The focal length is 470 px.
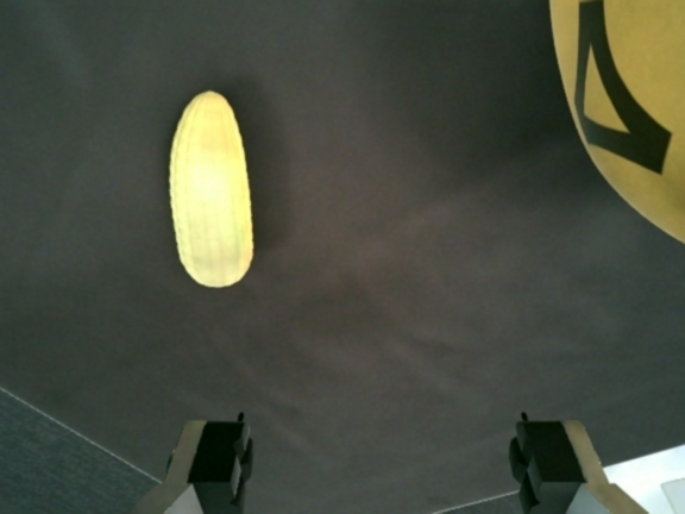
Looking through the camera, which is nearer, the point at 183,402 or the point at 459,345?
the point at 459,345

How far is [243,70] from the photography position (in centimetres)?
18.6

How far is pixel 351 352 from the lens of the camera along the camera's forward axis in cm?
27.8

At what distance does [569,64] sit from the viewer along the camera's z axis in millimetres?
125

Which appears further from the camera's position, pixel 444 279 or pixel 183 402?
pixel 183 402

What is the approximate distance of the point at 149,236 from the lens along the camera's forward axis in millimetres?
234

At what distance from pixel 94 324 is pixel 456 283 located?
20.5cm

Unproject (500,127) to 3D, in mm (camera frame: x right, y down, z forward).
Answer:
(67, -55, 195)

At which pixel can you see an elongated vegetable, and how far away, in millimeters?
[215, 205], 187 millimeters

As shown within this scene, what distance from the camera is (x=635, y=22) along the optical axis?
86mm

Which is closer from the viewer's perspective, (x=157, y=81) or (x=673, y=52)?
(x=673, y=52)

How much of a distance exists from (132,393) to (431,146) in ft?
0.804

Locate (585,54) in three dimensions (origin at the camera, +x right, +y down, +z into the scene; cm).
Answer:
(5.7, -4.8, 10.8)

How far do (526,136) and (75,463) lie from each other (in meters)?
1.620

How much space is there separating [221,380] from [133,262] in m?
0.097

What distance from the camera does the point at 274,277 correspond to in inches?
9.72

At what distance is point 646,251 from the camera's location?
22.8 centimetres

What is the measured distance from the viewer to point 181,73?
18.8 cm
